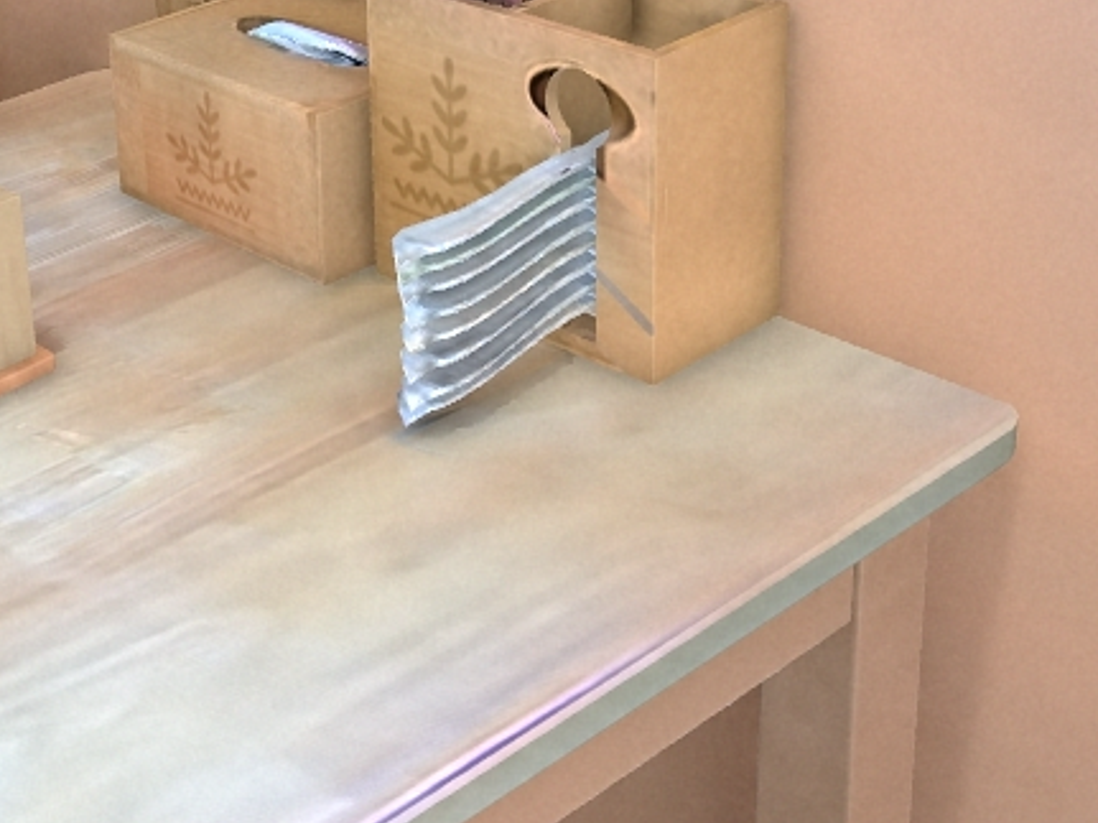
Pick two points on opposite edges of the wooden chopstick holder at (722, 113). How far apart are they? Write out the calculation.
Real span ≈ 18.4 cm
Opposite edges: (372, 153), (781, 168)
Span in pixels = sqrt((781 - 372)^2 + (168 - 153)^2) = 409 px
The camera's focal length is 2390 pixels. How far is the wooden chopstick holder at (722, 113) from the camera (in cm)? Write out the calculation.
Depth = focal length * real span / span in pixels = 2390 * 18.4 / 409 = 107.5 cm
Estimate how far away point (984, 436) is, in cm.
95.3
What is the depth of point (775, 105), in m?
1.01
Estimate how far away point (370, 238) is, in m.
1.11
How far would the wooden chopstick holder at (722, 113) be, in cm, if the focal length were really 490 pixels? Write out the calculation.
Depth = focal length * real span / span in pixels = 490 * 18.4 / 409 = 22.0 cm
